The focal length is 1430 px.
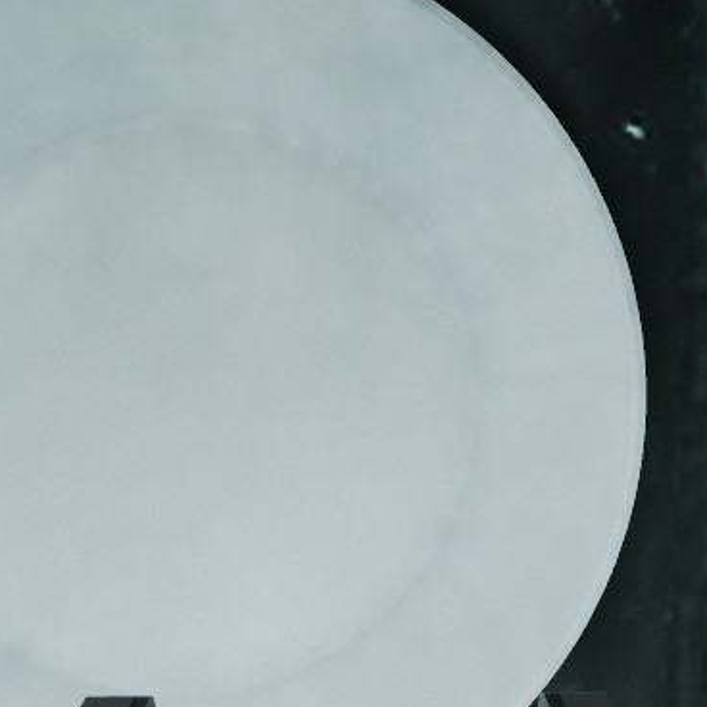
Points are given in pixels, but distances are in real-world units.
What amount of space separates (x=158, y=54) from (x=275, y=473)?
0.313 ft

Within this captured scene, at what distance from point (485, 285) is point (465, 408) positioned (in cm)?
2.9

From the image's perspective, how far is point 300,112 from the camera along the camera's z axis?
0.318 m

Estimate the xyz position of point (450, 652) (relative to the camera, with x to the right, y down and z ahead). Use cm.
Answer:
(2.3, 7.1, 33.5)

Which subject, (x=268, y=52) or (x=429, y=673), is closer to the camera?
(x=268, y=52)

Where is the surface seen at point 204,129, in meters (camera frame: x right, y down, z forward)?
(-0.032, -0.048, 0.316)

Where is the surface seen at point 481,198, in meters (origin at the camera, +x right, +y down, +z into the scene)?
(0.029, -0.035, 0.325)

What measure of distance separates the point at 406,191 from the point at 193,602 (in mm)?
106

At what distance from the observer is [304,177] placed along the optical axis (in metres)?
0.322

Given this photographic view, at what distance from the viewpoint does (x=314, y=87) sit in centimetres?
31.5

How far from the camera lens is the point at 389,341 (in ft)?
1.086

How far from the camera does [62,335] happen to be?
31.4 centimetres

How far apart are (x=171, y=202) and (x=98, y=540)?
77 millimetres

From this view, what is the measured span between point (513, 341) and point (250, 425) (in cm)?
6.4

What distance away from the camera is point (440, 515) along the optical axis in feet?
1.112

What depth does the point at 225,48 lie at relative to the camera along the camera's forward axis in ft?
1.013

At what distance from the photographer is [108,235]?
1.031 feet

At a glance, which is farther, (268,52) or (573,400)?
(573,400)

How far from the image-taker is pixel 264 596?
331 mm
